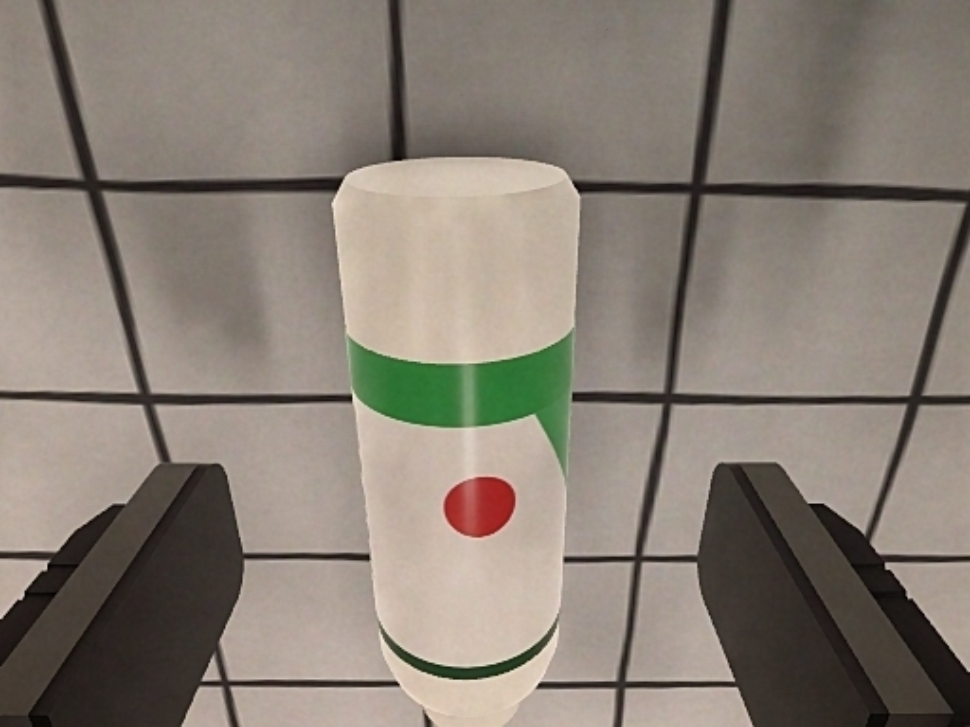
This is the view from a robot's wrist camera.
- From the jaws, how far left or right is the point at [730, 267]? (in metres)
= right 0.043
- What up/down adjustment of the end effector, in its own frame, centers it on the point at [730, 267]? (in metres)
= up 0.023
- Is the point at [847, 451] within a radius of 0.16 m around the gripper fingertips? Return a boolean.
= true
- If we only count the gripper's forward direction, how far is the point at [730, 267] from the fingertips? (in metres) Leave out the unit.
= 0.036
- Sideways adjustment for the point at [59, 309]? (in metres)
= left 0.070
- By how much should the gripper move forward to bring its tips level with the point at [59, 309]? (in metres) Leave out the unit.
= 0.035
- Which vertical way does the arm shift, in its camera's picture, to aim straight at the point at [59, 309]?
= up
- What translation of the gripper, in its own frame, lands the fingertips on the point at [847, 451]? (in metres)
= right 0.072, down 0.013 and forward 0.036
